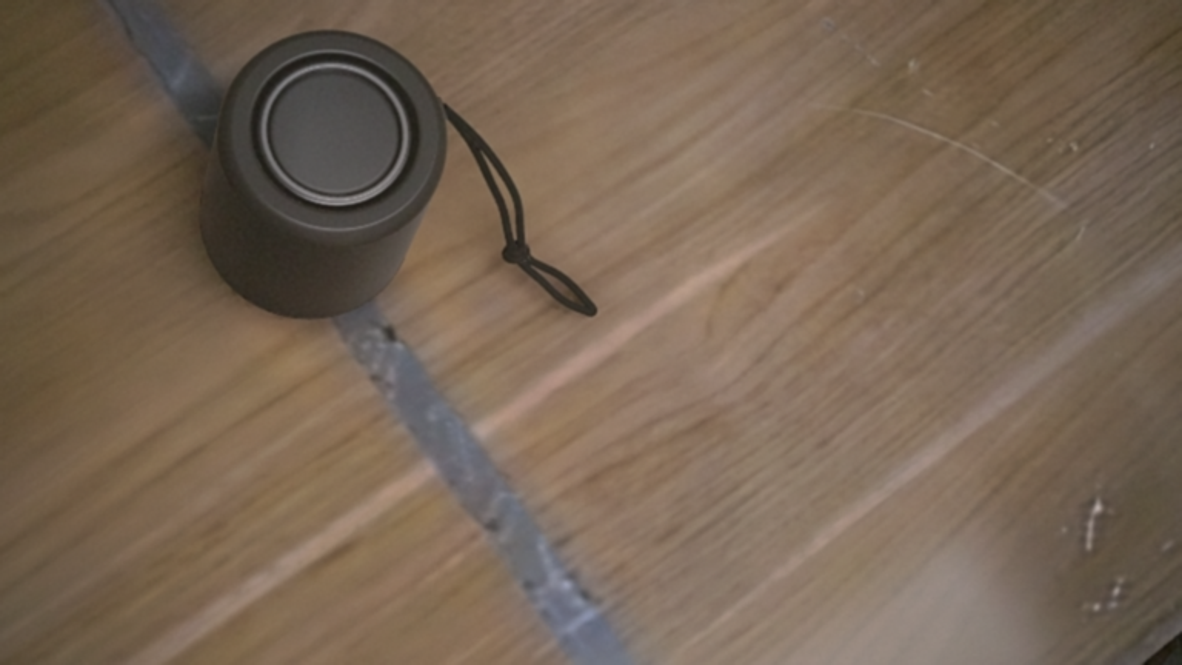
**Question:** how wide would u say the black speaker at (308, 159) is
Tell me briefly.
**Answer:** Close to 77mm.

